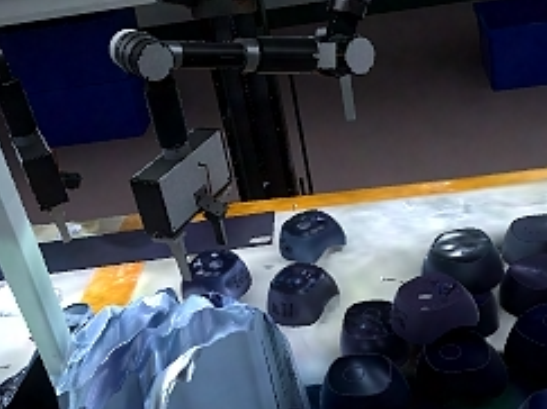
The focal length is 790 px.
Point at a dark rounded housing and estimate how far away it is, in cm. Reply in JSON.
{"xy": [307, 282], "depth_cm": 105.1}
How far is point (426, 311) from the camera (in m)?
0.89
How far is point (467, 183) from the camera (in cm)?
128.3
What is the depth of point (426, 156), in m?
2.96
